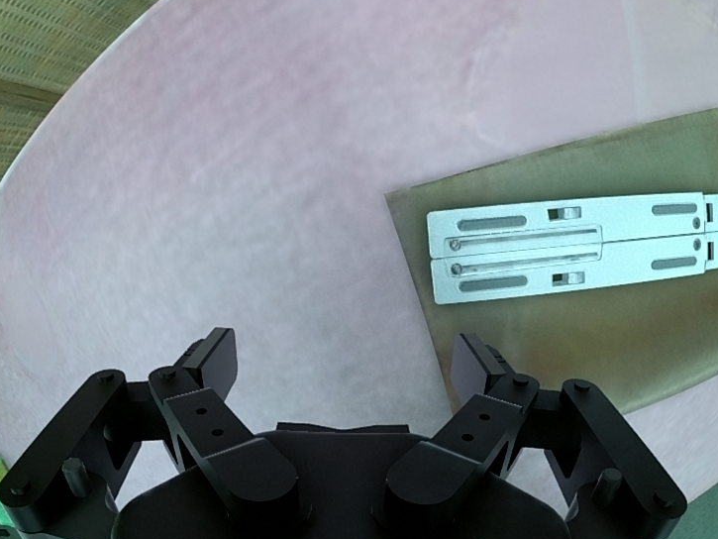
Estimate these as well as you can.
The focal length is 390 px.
- Give me the range from the camera to the spot at (270, 268). Round it.
- approximately 0.28 meters
- Answer this for the image: the spot at (380, 443) closer to the camera than the white folded laptop stand near (582, 252)? True or false?
- true
- What is the Euclidean distance between the white folded laptop stand near (582, 252) and the spot at (270, 268)? Round it.
- approximately 0.22 meters
- Using depth, how far is the spot at (579, 234) from the spot at (380, 443)? Round it.
- approximately 0.21 meters
- What's the distance to the spot at (235, 164) from the camera position? Round it.
- approximately 0.27 meters
- Which has the lower depth value, the spot at (95, 395) or the spot at (470, 98)?
- the spot at (95, 395)
- Which has more distance from the camera: the spot at (44, 530) or the spot at (579, 234)?
- the spot at (579, 234)
